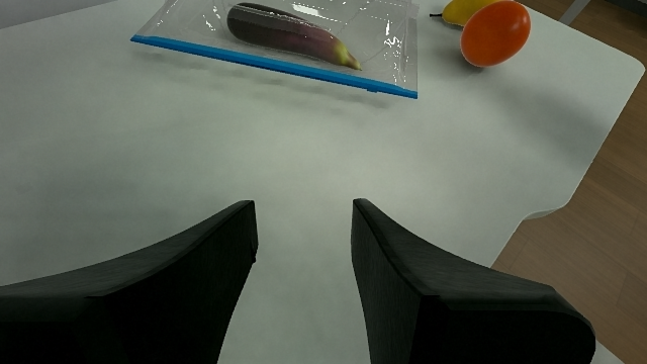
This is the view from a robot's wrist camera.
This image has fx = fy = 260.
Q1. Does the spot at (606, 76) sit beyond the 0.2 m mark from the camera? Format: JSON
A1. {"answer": true}

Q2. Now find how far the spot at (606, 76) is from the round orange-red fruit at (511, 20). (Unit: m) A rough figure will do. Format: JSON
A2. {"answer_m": 0.22}

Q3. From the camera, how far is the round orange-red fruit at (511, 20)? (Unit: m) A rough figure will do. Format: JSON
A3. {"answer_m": 0.31}

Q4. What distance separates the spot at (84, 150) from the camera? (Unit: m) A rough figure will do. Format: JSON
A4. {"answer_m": 0.24}

